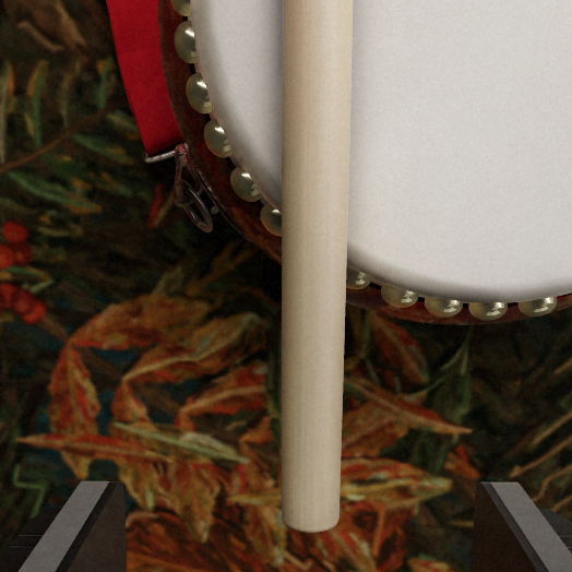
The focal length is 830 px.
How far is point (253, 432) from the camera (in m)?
0.340
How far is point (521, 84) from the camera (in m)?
0.204
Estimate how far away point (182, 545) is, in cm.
35.0
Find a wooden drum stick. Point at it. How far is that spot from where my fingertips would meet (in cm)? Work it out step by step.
Where the fingertips would meet: pixel (300, 533), depth ≈ 15.1 cm
Wooden drum stick: pixel (314, 72), depth ≈ 18.7 cm
Forward = object depth − fingertip depth = 18.7 − 15.1 = 3.6 cm
Right of the fingertips ≈ 0.3 cm
Down from the fingertips ≈ -9.6 cm
Distance = √(forward² + right² + down²) = √(3.6² + 0.3² + (-9.6)²) = 10.3 cm
